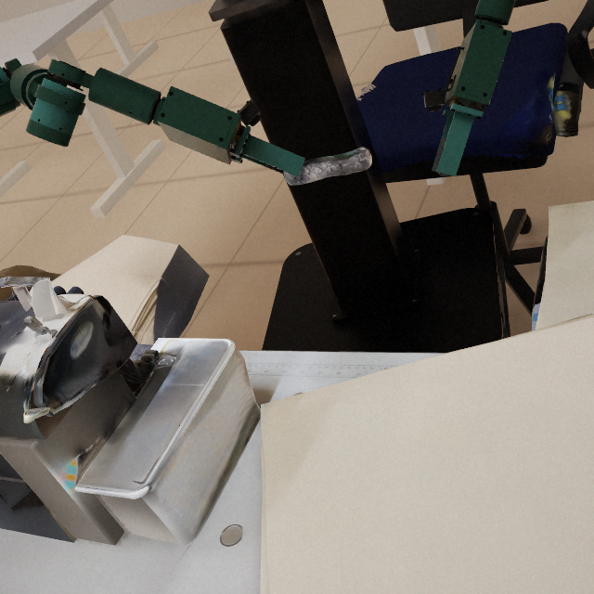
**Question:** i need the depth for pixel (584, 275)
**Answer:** Approximately 108.1 cm.

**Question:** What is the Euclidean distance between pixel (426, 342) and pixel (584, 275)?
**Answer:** Approximately 38.4 cm.

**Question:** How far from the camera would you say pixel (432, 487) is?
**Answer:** Approximately 72.7 cm.

